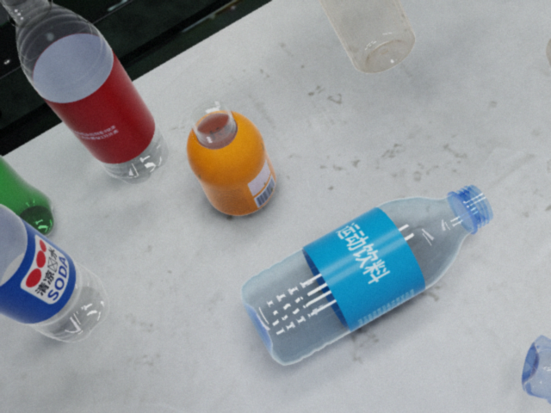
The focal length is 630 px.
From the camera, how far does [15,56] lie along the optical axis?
0.682 meters

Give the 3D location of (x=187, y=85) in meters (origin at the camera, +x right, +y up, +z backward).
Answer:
(-0.089, 0.122, -0.634)

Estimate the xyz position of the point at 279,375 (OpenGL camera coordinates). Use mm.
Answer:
(3, -134, -500)

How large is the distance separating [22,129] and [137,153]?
0.187 metres

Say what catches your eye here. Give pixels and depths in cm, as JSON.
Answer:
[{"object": "orange plastic bottle", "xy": [243, 168], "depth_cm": 49.3}, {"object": "clear plastic bottle", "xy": [86, 84], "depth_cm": 45.3}]

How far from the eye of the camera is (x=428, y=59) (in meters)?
0.601

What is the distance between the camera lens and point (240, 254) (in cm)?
54.8

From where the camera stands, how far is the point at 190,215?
1.876ft

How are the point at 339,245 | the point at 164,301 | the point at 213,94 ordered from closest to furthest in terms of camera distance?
the point at 339,245 → the point at 164,301 → the point at 213,94

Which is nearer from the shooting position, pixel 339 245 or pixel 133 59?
pixel 339 245

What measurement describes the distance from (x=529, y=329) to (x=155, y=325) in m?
0.301

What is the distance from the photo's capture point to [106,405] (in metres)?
0.511

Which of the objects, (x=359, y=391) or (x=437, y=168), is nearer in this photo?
(x=359, y=391)

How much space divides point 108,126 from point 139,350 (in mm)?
187

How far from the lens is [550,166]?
1.762 feet

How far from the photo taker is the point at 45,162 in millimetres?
622

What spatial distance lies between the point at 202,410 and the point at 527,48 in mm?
437

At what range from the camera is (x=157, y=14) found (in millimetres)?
679
